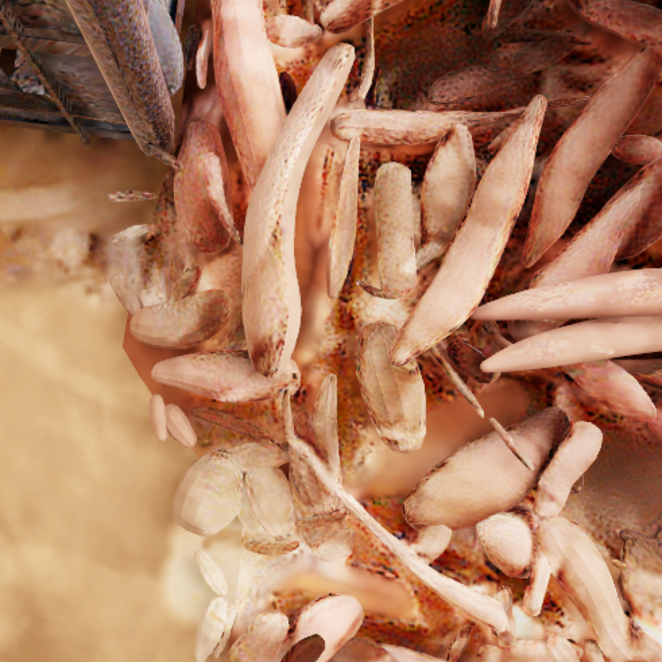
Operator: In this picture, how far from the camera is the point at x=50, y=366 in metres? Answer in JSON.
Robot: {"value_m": 0.270}
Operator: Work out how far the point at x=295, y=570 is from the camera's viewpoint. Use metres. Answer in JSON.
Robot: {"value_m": 0.276}
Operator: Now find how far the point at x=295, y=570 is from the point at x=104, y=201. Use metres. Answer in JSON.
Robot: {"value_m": 0.174}
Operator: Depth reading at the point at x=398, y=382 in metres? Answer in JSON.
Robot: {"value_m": 0.253}
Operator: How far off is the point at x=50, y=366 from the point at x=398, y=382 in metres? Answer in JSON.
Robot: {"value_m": 0.143}
